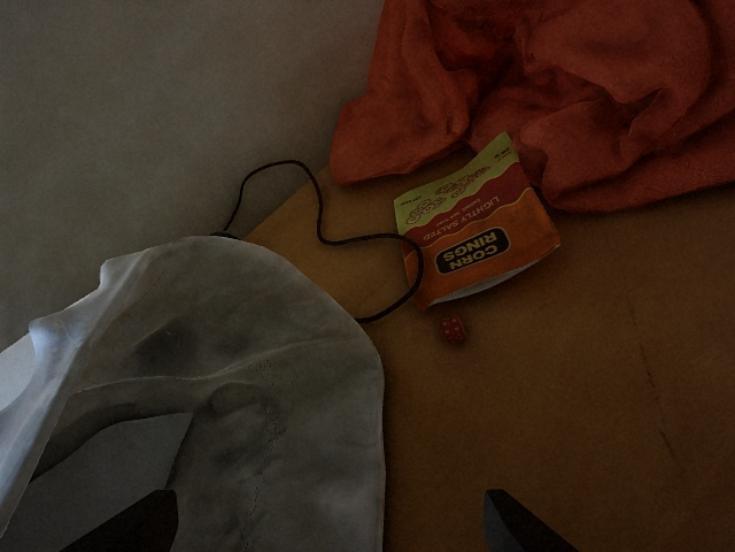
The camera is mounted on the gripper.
In which lateral direction, left or right, does the dark cord located at (396, 236) sit relative to the gripper?
In the photo, the dark cord located at (396, 236) is found to the right of the gripper.
I need to know whether the red die is less than 280mm from the hand's fingertips.
Yep
how much do i slide the jaws over and up or down so they're lined up on the orange packet
The planar move that aligns the end effector with the orange packet is 91mm to the right and 48mm up.
How much more must the gripper move forward for its fingers to be level with the spot at pixel (252, 343)?
The gripper's remaining advance to be level with the spot at pixel (252, 343) is 188mm.
How far does the spot at pixel (355, 510) sit from the gripper fingertips?
The Euclidean distance from the gripper fingertips to the spot at pixel (355, 510) is 193mm.
How much further along its pointing direction must the tool tip go to reach the level of the dark cord located at (396, 236)?
The axial distance from the jaws to the dark cord located at (396, 236) is 287mm.
how about the dark cord located at (396, 236), up or down from the gripper axis in the gripper cam?
In image space, the end effector points at the dark cord located at (396, 236) after moving up.
